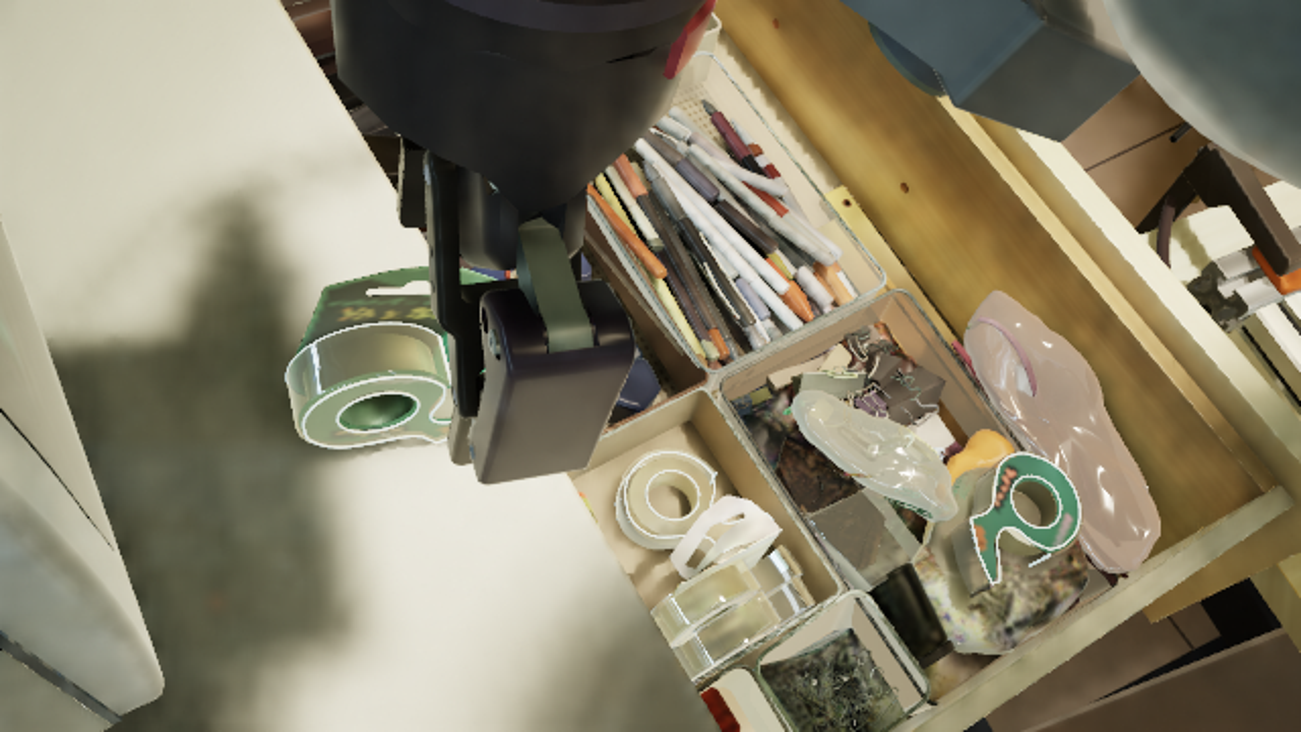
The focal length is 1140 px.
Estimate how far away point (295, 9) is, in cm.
78.5
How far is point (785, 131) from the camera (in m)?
0.859
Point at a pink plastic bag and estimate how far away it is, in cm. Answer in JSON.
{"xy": [1017, 352], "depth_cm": 69.2}
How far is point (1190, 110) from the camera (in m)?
0.106
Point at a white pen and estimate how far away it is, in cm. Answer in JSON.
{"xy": [645, 147], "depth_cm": 78.5}
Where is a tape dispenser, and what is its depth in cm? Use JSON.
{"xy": [1060, 509], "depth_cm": 65.8}
